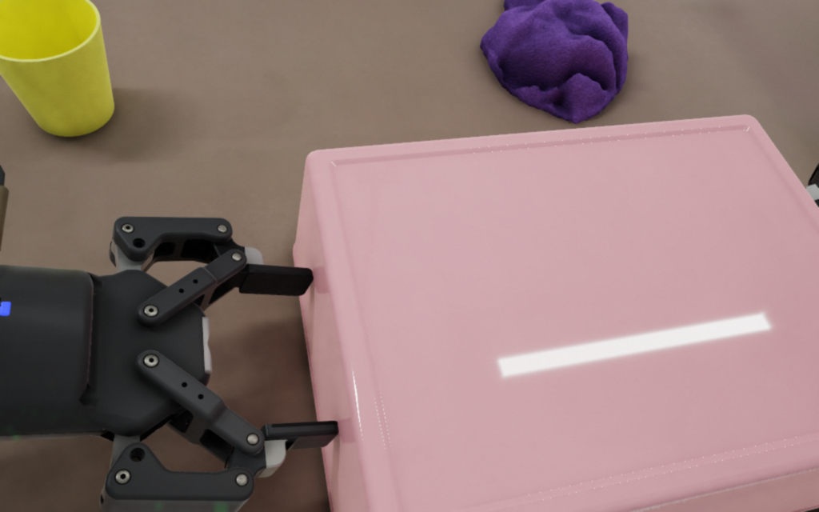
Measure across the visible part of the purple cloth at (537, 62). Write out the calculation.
Real size ≈ 12.2 cm
Opposite edges: (487, 62), (626, 62)
Size in the image = 626 - 487 = 139 px
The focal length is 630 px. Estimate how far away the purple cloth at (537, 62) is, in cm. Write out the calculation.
Distance from the camera = focal length × real size / size in the image = 630 × 12.2 / 139 = 55.3 cm
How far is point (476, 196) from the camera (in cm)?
35.4
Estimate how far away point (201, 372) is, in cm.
29.6
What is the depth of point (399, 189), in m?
0.351
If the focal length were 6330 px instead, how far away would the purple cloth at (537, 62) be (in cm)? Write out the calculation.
Distance from the camera = focal length × real size / size in the image = 6330 × 12.2 / 139 = 555.6 cm
